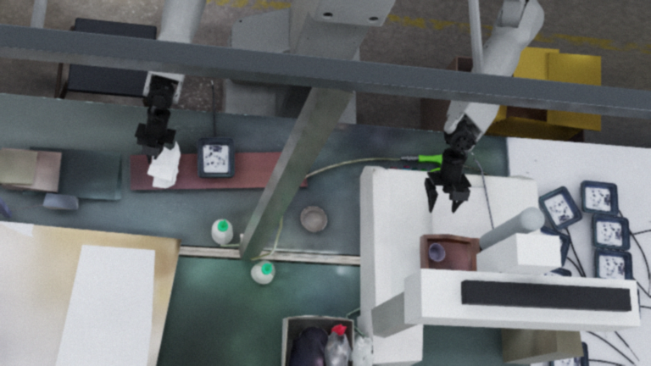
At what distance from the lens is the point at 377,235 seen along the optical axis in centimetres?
218.7

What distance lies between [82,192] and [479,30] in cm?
140.2

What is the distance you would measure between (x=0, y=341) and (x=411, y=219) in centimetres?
114.4

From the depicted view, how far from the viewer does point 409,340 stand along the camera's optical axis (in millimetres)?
2132

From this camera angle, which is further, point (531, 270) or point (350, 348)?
point (350, 348)

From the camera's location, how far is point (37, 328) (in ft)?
6.833

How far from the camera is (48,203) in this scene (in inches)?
83.74

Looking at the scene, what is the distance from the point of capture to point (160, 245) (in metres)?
2.212

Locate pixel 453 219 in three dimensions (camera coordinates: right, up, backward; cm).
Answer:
(36.1, -10.1, -222.2)

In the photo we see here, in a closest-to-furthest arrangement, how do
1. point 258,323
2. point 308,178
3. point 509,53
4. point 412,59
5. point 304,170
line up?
1. point 304,170
2. point 509,53
3. point 258,323
4. point 308,178
5. point 412,59

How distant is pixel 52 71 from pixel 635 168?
2180 mm

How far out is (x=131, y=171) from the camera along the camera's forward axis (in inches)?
88.43

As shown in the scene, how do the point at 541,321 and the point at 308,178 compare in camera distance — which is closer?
the point at 541,321

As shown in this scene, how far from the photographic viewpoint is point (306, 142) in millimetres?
1295

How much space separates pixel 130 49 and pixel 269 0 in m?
2.442

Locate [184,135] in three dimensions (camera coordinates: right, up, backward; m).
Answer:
(-0.416, 0.141, -2.329)

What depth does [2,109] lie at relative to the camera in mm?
2246
